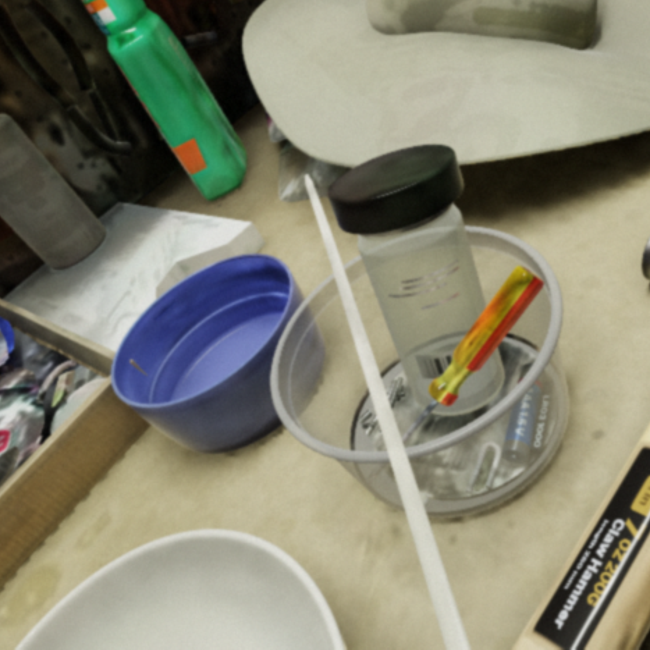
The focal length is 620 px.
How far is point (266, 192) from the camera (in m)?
0.517
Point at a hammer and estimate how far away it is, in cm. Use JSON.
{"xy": [611, 599], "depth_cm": 17.9}
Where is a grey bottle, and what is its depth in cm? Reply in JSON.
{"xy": [18, 176], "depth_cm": 46.1}
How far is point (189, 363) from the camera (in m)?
0.375
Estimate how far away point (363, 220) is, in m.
0.212
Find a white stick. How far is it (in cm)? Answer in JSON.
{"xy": [443, 611], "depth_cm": 15.5}
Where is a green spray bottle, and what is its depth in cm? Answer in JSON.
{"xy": [131, 39], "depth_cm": 46.4}
